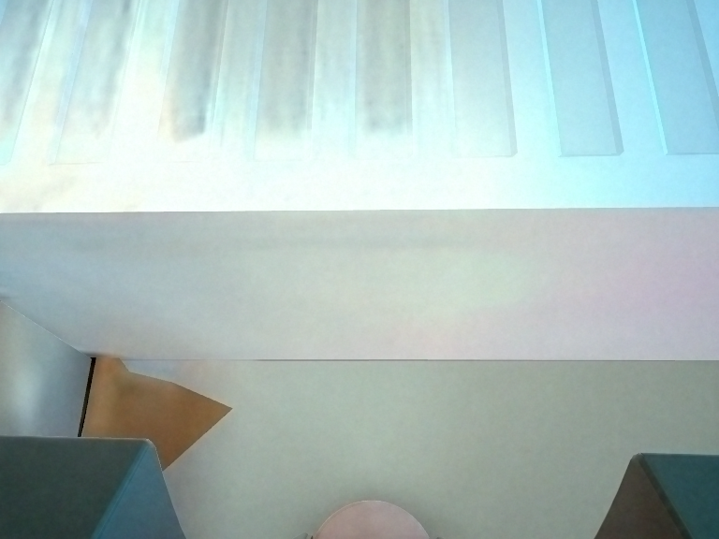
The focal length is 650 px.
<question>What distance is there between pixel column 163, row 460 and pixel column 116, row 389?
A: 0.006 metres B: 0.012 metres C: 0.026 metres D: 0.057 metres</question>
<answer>C</answer>
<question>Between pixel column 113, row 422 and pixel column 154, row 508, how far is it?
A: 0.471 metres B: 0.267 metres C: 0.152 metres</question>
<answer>C</answer>
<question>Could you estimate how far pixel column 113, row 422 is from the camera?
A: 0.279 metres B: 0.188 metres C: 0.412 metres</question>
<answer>B</answer>
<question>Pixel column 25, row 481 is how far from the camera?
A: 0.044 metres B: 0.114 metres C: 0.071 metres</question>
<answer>A</answer>
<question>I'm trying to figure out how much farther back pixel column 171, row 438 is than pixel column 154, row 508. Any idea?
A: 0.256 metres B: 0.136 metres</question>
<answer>B</answer>
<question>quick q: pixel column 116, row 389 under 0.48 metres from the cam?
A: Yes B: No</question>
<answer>A</answer>
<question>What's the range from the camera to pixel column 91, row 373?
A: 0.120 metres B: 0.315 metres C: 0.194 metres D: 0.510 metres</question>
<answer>C</answer>
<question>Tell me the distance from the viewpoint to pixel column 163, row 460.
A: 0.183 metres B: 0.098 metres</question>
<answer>A</answer>
